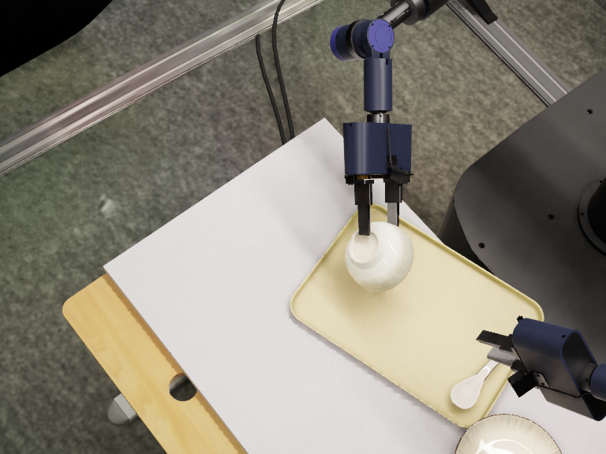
Of the spot at (x=73, y=164) and the white ceramic soup spoon located at (x=465, y=394), the shallower in depth is the white ceramic soup spoon located at (x=465, y=394).
The white bowl located at (x=387, y=251) is at a depth of 5.0 ft.
Along the camera's viewing axis, the spot at (x=399, y=122) is 8.2 ft out.
In camera coordinates, the spot at (x=473, y=150) has a depth of 8.1 ft.
Between the spot at (x=6, y=388) and the spot at (x=168, y=413), the one more in the foreground is the spot at (x=168, y=413).
